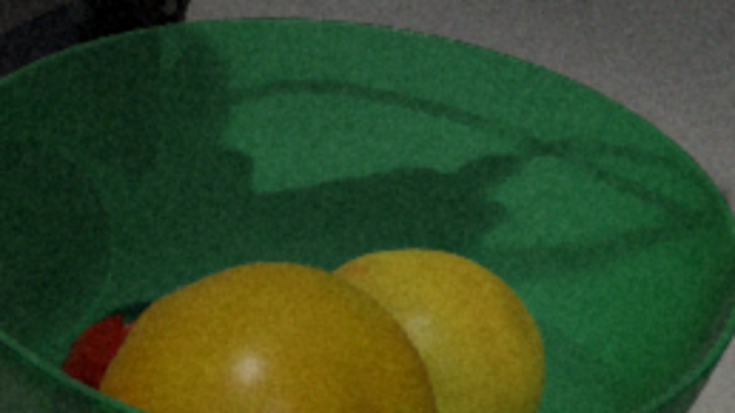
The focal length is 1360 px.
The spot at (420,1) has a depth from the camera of 56.5 centimetres.
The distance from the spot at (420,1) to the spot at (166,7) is 24.5 centimetres.
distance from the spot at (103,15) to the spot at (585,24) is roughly 27.3 centimetres
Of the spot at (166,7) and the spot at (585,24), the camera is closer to the spot at (166,7).
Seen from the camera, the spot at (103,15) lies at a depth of 34.2 centimetres.
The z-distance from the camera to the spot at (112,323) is 28.0 centimetres.
